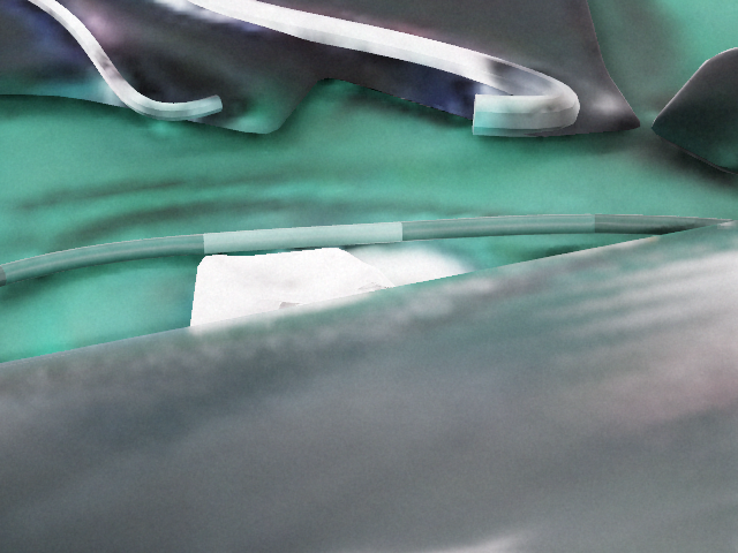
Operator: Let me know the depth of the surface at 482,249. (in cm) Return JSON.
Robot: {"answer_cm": 37.1}
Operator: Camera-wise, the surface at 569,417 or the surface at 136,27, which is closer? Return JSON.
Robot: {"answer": "surface at 569,417"}
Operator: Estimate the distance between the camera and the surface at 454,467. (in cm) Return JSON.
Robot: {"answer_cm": 19.1}
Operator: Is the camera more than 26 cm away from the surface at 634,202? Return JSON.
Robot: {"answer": true}
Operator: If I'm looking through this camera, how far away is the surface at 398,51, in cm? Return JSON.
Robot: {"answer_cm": 42.0}
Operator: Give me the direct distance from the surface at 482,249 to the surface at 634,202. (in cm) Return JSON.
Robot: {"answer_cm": 5.2}
